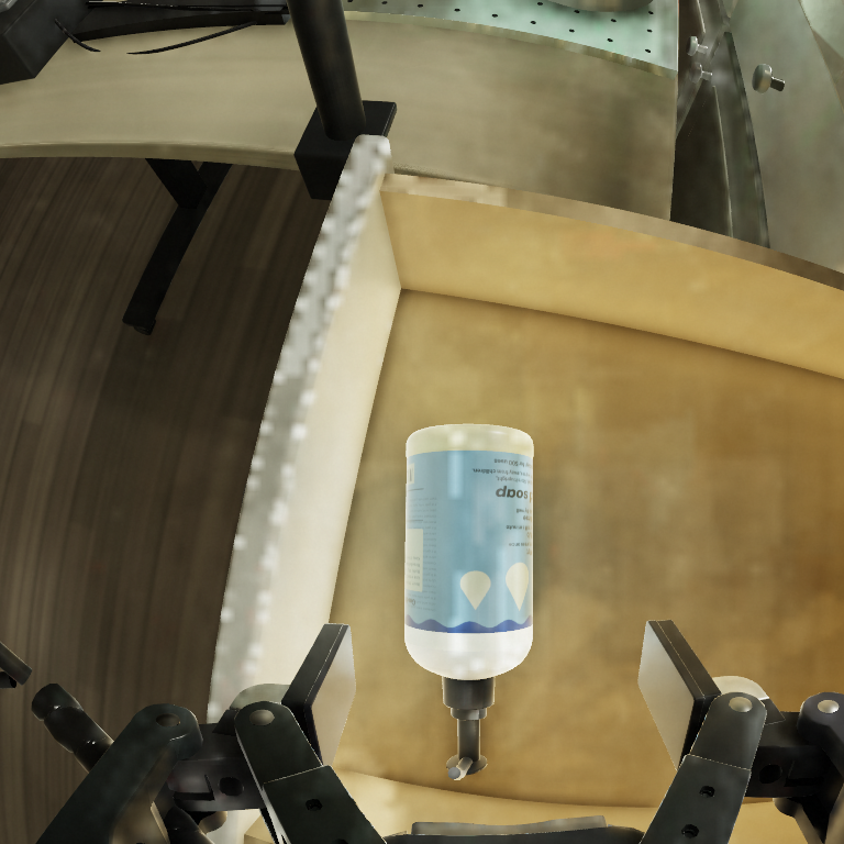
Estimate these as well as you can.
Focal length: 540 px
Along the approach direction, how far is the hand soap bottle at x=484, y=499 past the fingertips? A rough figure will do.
0.11 metres
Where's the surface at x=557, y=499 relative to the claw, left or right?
right
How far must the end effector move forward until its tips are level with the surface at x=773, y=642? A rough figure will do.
0.14 metres
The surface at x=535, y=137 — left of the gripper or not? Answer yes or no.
no
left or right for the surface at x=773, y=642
right
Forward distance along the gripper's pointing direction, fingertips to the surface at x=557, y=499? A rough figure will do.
0.17 metres
